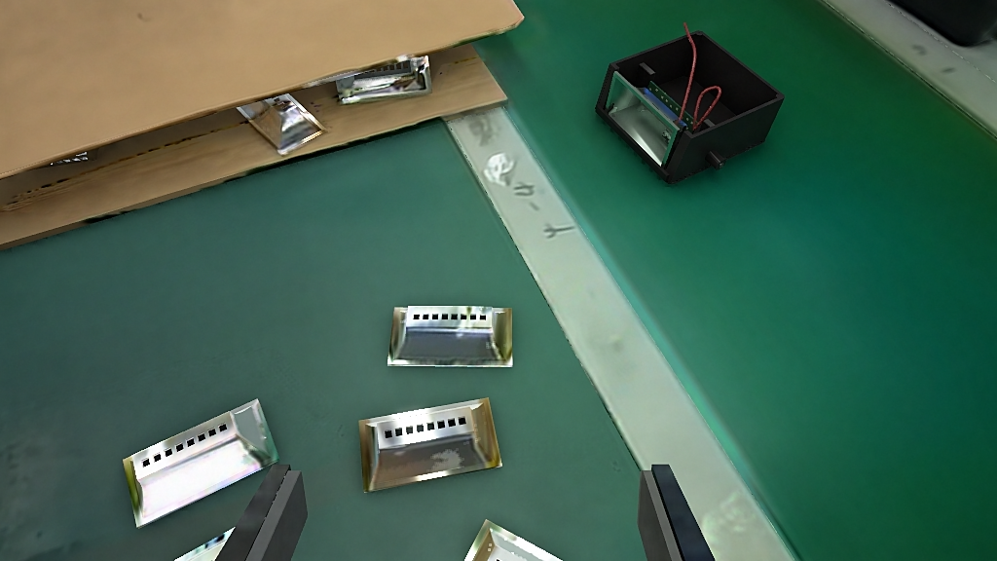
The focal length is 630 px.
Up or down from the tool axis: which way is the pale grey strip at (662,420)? down
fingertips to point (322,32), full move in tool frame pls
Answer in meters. left: 0.109 m, up: 0.099 m and forward: 0.324 m
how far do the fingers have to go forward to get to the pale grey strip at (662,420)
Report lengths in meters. about 0.134 m
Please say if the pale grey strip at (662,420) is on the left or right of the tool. right
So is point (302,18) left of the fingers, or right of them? left
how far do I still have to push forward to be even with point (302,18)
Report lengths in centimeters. about 33.8 cm
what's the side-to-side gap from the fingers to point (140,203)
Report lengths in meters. left: 0.207 m
